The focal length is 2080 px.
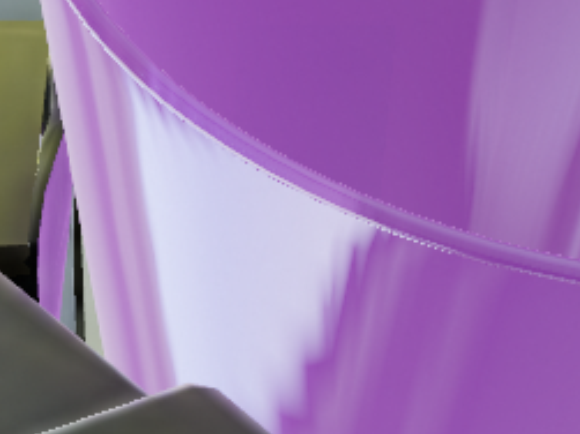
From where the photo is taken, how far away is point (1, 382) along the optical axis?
0.105 metres

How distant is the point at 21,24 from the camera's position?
153 millimetres

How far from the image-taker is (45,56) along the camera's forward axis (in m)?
0.148

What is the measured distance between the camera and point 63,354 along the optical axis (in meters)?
0.108
